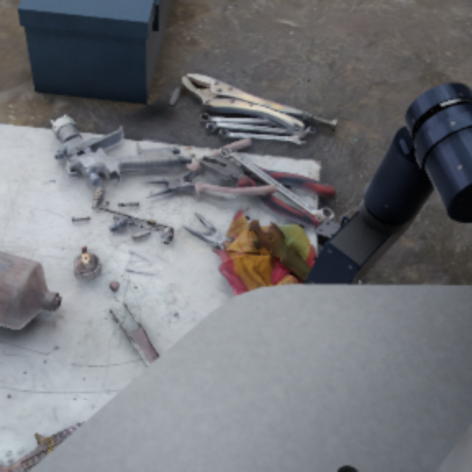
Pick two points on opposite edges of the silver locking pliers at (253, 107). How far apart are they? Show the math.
Physical size ≈ 20.8 cm
Edges: (182, 84), (304, 125)
Size in the image = √((304 - 182)² + (125 - 84)²) = 129 px
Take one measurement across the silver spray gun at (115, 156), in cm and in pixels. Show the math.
Physical size ≈ 19.7 cm
Edges: (54, 154), (191, 159)
Size in the image = √((191 - 54)² + (159 - 154)²) = 137 px
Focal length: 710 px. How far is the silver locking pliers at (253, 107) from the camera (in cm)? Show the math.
Depth = focal length · physical size / size in the image = 710 · 20.8 / 129 = 114.5 cm
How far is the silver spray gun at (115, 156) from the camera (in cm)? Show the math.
Depth = focal length · physical size / size in the image = 710 · 19.7 / 137 = 102.1 cm
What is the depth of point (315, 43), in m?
1.25
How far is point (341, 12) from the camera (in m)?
1.32
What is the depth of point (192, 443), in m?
0.37
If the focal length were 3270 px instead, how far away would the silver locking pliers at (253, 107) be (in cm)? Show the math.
Depth = focal length · physical size / size in the image = 3270 · 20.8 / 129 = 527.3 cm
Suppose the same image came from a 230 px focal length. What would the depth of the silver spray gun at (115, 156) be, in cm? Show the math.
Depth = focal length · physical size / size in the image = 230 · 19.7 / 137 = 33.1 cm
